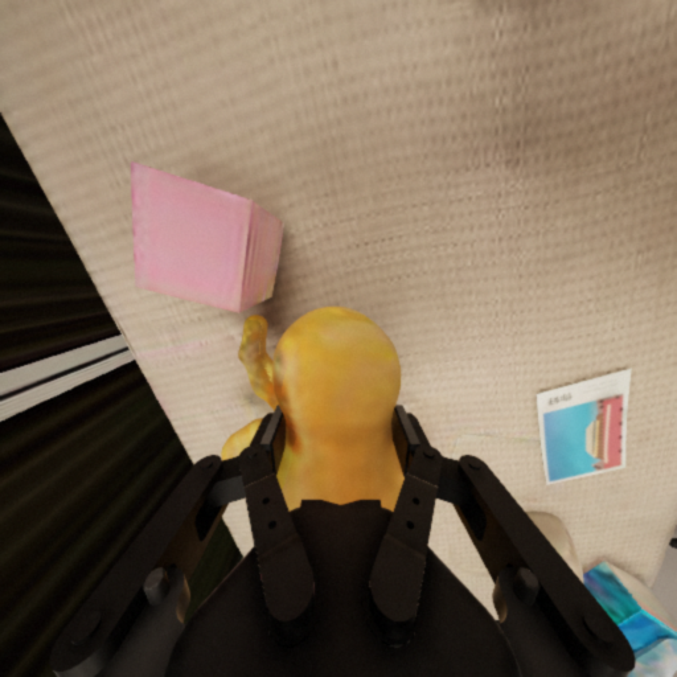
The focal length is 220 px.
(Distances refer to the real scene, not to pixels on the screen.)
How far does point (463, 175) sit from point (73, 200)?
1.115ft

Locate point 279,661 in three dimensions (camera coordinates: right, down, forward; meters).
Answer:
(-0.013, 0.074, 0.051)

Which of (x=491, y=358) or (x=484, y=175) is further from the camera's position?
(x=491, y=358)

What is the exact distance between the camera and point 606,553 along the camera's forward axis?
0.325 metres

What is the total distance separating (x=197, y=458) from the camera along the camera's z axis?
0.938ft

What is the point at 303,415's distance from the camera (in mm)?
118

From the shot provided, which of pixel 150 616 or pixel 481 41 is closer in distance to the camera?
pixel 150 616

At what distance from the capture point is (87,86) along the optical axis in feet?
0.565

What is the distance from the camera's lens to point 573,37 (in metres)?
0.158

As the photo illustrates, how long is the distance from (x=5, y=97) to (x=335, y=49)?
0.858ft

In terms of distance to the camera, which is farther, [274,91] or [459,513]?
[274,91]

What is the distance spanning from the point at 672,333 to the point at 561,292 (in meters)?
0.128

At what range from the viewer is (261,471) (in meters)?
0.097

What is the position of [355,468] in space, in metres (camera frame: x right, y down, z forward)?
(0.009, 0.074, 0.125)

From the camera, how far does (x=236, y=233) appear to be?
135mm

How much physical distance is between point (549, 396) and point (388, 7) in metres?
0.364

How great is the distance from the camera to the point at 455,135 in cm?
17.7
